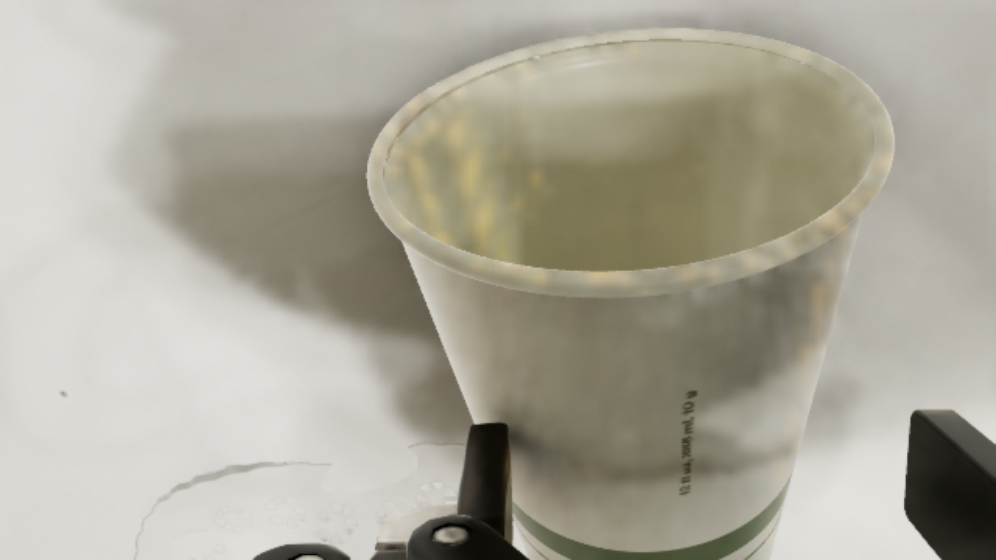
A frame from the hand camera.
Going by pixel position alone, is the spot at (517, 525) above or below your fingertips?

Below

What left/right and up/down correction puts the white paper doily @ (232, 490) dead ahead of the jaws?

12.0 cm left, 5.1 cm down

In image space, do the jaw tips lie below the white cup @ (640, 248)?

Yes

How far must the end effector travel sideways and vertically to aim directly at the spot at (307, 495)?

9.8 cm left, 5.4 cm down

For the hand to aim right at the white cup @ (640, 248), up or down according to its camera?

Up

